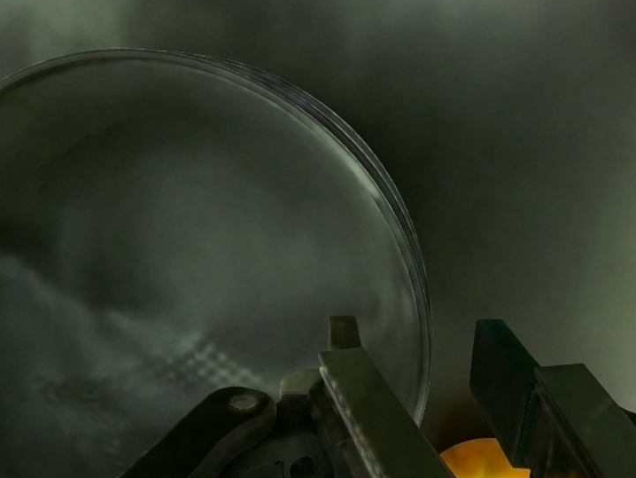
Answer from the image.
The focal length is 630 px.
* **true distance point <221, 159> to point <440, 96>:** 8.8cm.
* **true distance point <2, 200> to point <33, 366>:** 6.5cm.
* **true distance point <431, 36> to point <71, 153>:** 13.8cm.
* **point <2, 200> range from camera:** 21.7cm.
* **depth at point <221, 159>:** 22.4cm.
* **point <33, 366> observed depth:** 23.7cm.
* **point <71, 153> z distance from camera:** 22.0cm.
